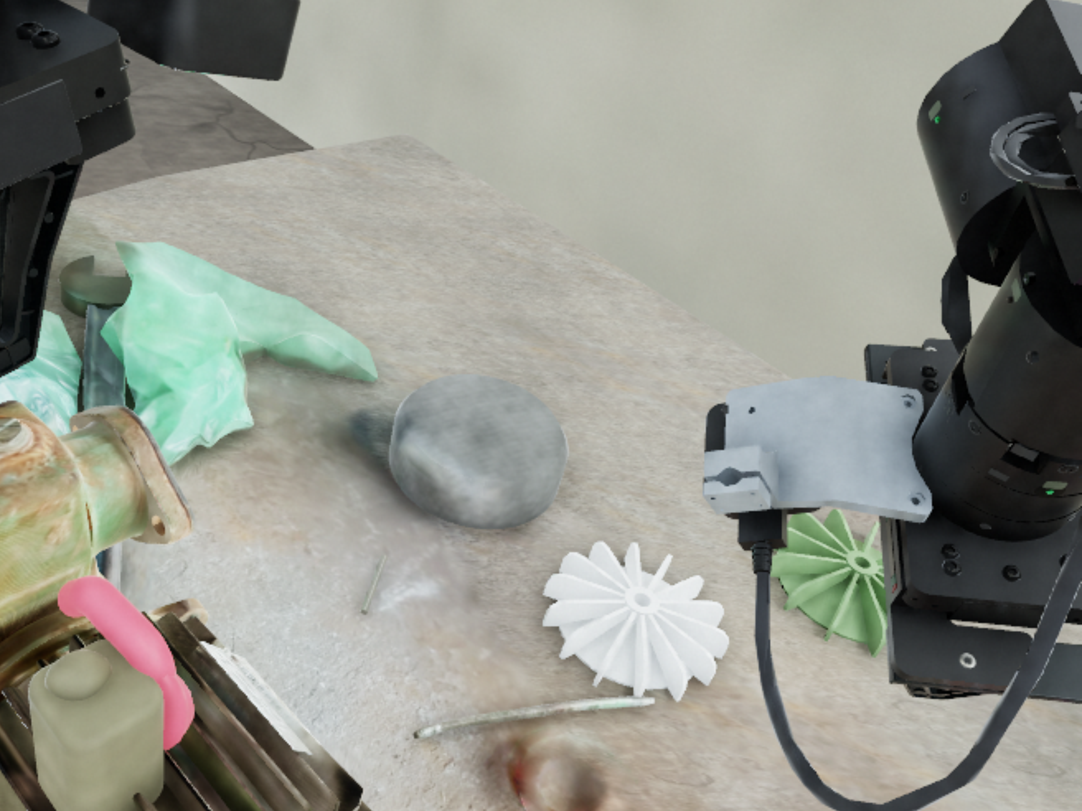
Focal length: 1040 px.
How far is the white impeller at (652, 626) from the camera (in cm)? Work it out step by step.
Real size: about 10.6 cm
Endpoints: (544, 591), (725, 651)
Size in the image = sqrt((725 - 544)^2 + (651 - 591)^2) = 191 px
Depth = focal length * real size / size in the image = 1040 * 10.6 / 191 = 57.7 cm
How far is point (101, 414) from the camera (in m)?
0.397
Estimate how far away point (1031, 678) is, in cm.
24.7
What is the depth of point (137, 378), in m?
0.644
